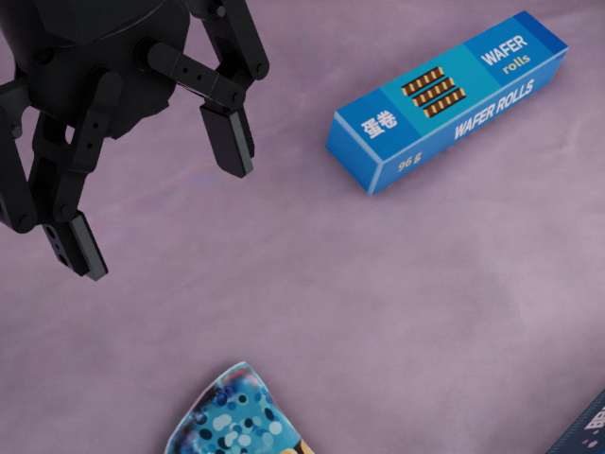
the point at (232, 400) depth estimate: 0.589m
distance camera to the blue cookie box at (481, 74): 0.743m
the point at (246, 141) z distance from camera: 0.486m
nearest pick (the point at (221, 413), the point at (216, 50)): The point at (216, 50)
